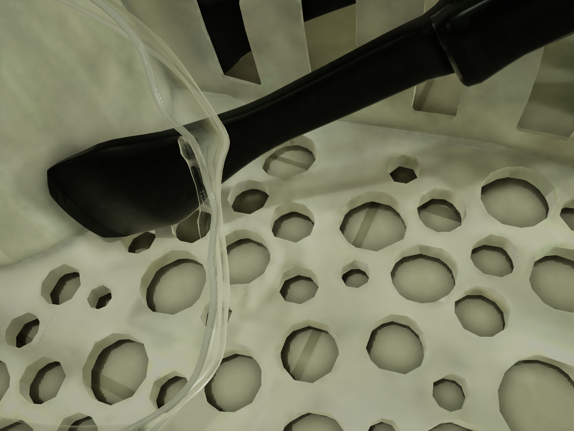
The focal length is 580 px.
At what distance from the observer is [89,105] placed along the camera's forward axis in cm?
20.1

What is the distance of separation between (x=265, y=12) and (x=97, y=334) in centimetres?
12.8

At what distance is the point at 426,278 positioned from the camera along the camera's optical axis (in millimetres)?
212

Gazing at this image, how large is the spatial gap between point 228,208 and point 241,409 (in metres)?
0.075

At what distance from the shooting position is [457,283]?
0.195 m

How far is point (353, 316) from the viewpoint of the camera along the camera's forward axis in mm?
195

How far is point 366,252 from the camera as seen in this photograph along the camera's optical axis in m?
0.205

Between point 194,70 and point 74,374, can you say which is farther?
point 194,70

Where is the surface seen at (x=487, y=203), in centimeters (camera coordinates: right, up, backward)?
(7.7, 0.5, -22.2)

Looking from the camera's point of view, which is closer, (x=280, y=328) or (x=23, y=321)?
(x=280, y=328)

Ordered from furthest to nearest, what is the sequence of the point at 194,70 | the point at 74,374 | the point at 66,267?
the point at 194,70 > the point at 66,267 > the point at 74,374

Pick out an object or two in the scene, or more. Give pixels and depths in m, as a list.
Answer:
- white dish rack (390,399): 0.181 m

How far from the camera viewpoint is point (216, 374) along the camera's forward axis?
207 mm

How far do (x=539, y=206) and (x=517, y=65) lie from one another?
0.059 meters

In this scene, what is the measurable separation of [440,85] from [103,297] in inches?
6.57

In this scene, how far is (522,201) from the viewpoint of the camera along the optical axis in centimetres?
22.1

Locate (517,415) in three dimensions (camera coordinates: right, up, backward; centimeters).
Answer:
(7.4, -6.4, -18.6)

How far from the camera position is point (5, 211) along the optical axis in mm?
203
